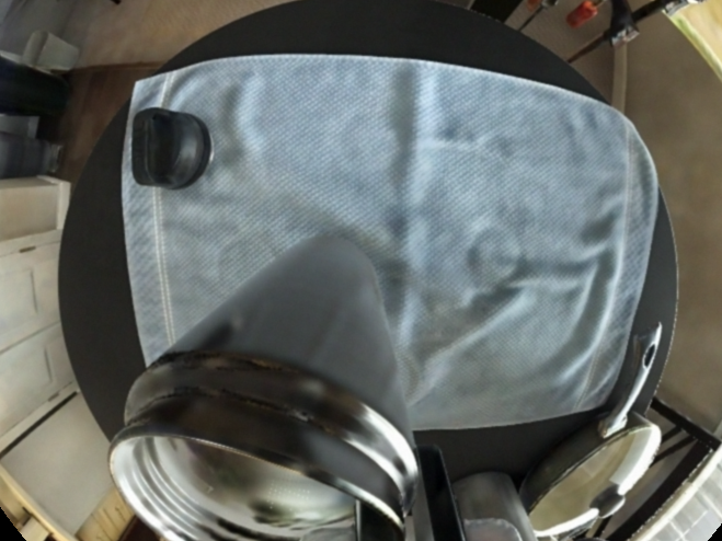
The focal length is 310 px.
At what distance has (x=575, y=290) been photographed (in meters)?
0.291

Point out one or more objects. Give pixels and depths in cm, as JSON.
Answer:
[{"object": "metal bottle", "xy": [254, 434], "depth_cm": 4.5}, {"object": "black lid", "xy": [184, 136], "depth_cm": 22.1}, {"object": "frying pan", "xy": [585, 441], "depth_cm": 30.3}]

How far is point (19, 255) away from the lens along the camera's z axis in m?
0.791

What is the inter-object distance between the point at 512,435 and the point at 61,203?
1.930 m

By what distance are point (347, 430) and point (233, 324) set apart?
0.038 m

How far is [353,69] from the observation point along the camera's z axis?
0.812 ft

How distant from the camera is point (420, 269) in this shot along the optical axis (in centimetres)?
28.2

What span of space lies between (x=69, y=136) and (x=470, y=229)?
1.874 metres

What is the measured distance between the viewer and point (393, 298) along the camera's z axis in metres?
0.300

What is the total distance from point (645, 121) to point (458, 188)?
1140 mm

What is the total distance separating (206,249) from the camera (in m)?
0.294

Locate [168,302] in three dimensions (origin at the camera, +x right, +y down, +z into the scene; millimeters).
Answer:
(-228, 41, 315)

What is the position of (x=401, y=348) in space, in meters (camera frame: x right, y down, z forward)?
(0.042, 0.082, 0.314)

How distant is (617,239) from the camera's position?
0.891 ft

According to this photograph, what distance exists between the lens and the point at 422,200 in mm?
278

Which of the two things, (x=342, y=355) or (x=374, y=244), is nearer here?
(x=342, y=355)

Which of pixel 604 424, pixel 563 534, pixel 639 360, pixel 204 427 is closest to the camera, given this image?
pixel 204 427

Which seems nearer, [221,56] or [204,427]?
[204,427]
